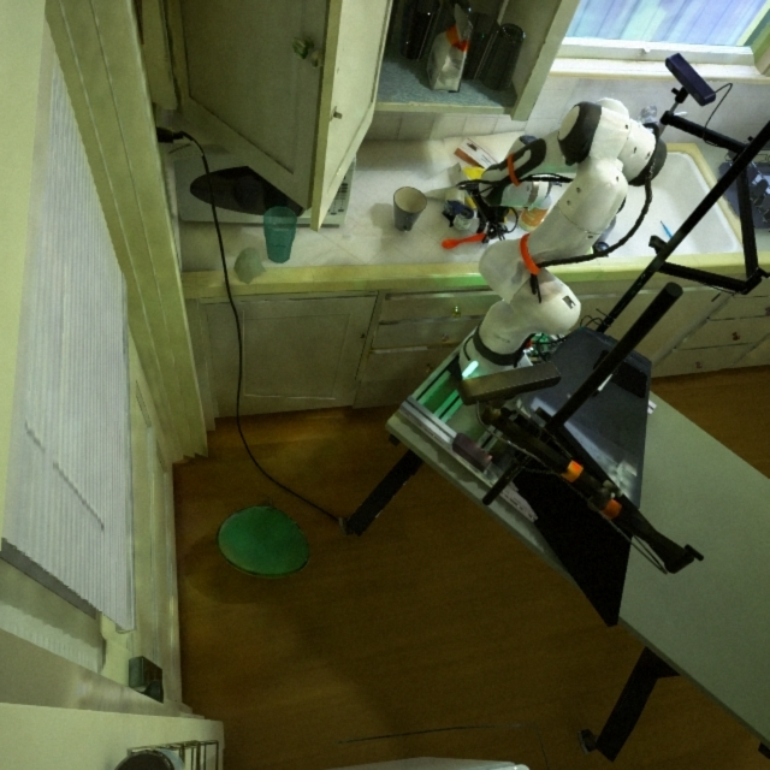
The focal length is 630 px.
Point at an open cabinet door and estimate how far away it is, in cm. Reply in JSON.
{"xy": [338, 128], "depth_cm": 124.5}
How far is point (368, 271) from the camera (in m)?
1.765
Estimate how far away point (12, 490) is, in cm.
51.3
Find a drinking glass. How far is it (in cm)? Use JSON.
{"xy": [504, 58], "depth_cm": 160.0}
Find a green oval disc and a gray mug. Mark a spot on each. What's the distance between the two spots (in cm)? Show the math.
Green oval disc: pixel (248, 539), depth ≈ 204.2 cm
Gray mug: pixel (408, 214), depth ≈ 177.7 cm
Offset across the image ≈ 110.7 cm
Depth offset = 204.2 − 177.7 = 26.5 cm
Total distance = √(offset across the image² + depth offset²) = √(110.7² + 26.5²) = 113.8 cm
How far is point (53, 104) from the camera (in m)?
0.787
